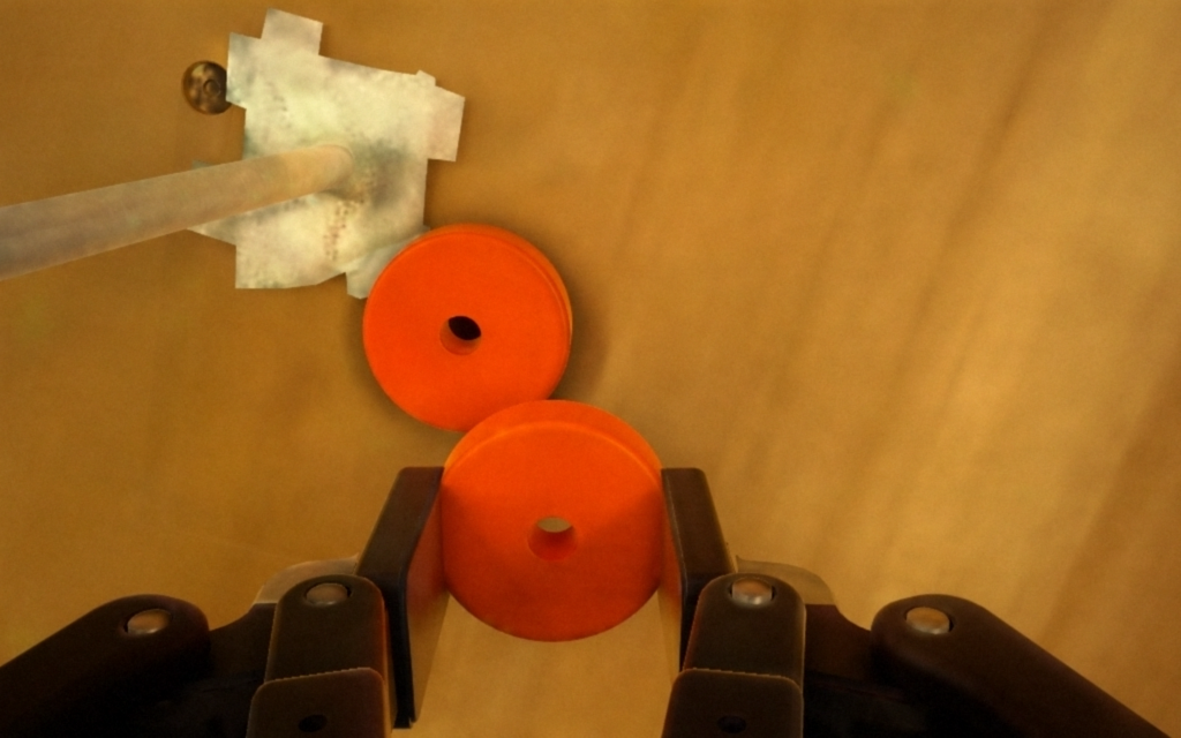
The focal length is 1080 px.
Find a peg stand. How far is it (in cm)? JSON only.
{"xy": [311, 174], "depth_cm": 17.2}
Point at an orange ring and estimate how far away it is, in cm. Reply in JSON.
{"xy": [533, 565], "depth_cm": 16.2}
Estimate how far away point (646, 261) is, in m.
0.20
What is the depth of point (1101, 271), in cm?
19.6
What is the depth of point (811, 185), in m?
0.19
